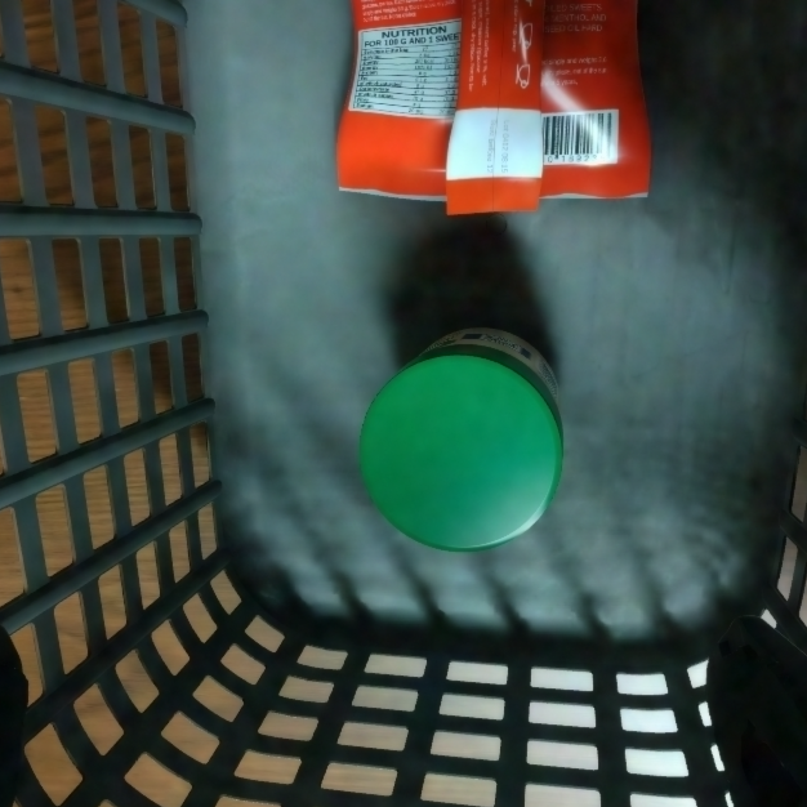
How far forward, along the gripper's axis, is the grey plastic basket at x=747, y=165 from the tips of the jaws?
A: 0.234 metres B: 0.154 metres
A

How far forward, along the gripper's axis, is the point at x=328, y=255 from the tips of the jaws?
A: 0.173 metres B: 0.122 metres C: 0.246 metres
C

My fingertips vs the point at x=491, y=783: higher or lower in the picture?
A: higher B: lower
A

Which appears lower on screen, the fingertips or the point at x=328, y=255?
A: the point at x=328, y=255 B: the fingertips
B

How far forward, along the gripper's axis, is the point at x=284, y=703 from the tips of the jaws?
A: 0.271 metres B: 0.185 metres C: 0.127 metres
C

